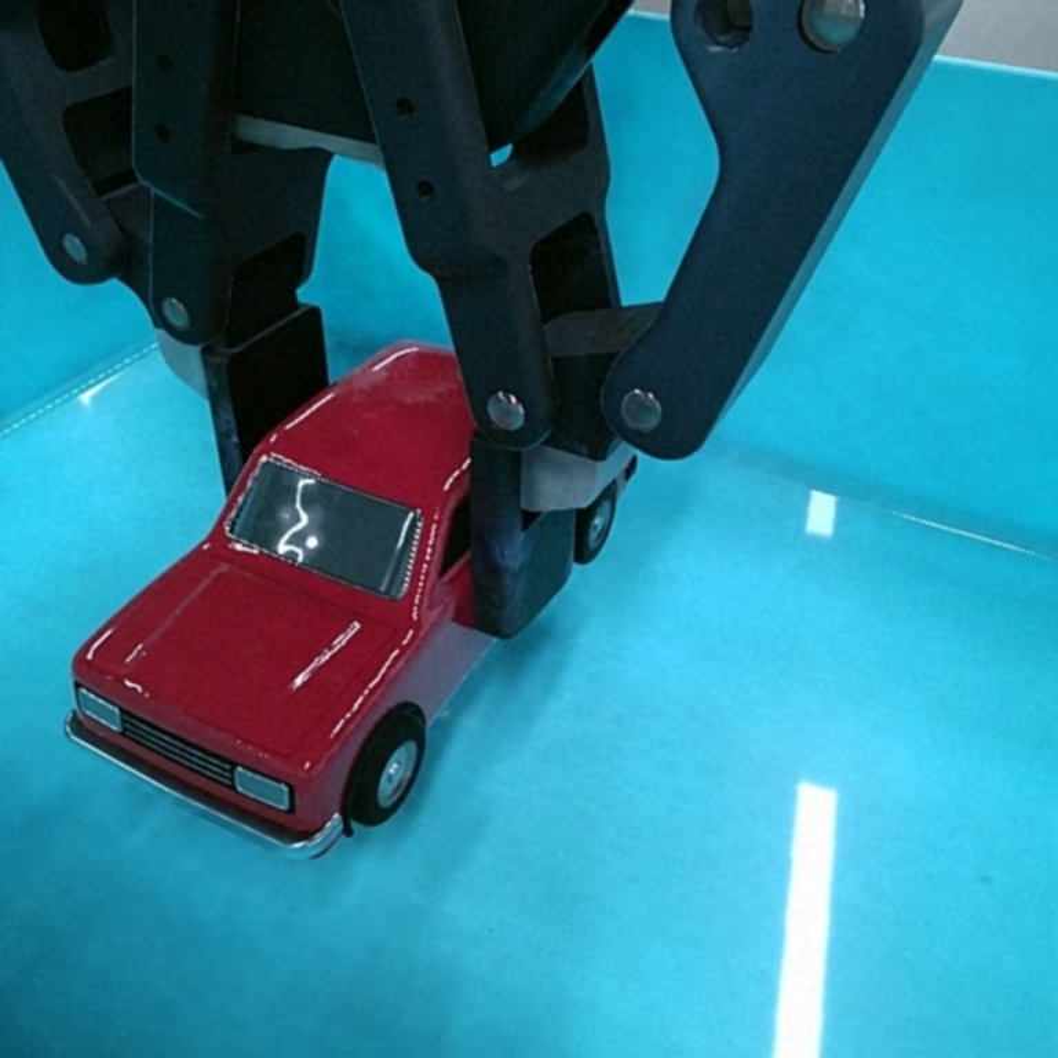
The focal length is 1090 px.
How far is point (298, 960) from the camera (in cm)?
16.4
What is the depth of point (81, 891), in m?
0.172
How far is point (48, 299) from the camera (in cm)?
27.9
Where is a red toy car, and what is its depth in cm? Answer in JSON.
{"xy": [248, 666], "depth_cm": 14.6}
